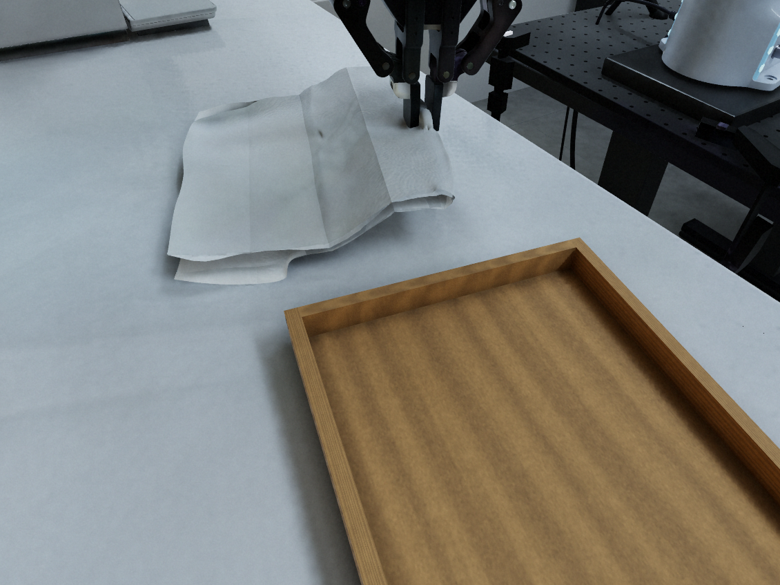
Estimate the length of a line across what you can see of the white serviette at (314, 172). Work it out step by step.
Actual span ≈ 19.3 cm
Opposite edges: (173, 215), (439, 135)
Span in pixels = √((439 - 173)² + (215 - 135)²) = 278 px
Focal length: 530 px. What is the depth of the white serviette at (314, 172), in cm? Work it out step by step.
Distance = focal length · actual span / span in pixels = 530 · 19.3 / 278 = 36.8 cm
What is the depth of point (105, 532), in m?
0.227
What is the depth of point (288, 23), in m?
0.676
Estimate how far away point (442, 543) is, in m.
0.222
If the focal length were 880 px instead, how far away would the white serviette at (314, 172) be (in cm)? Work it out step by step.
Distance = focal length · actual span / span in pixels = 880 · 19.3 / 278 = 61.1 cm
